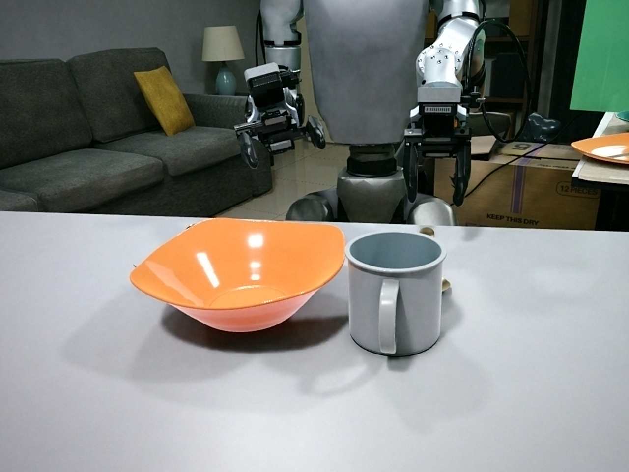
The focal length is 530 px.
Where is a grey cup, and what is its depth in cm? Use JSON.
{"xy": [389, 291], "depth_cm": 41.0}
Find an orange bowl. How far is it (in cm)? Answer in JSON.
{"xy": [285, 255], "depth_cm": 58.1}
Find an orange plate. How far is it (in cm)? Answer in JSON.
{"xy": [619, 152], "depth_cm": 101.6}
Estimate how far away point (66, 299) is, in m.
0.58
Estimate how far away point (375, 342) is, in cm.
45.3
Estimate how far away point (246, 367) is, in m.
0.45
